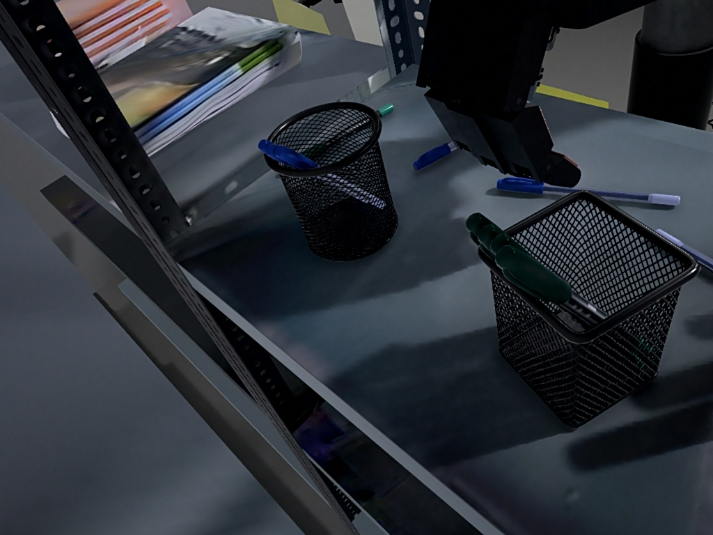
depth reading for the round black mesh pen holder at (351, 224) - 49.4 cm
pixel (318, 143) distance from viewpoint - 58.4 cm
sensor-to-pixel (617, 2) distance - 32.3 cm
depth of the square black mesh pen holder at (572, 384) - 33.9 cm
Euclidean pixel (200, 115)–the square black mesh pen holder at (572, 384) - 50.0 cm
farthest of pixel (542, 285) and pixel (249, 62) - pixel (249, 62)
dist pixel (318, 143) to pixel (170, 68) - 23.9 cm
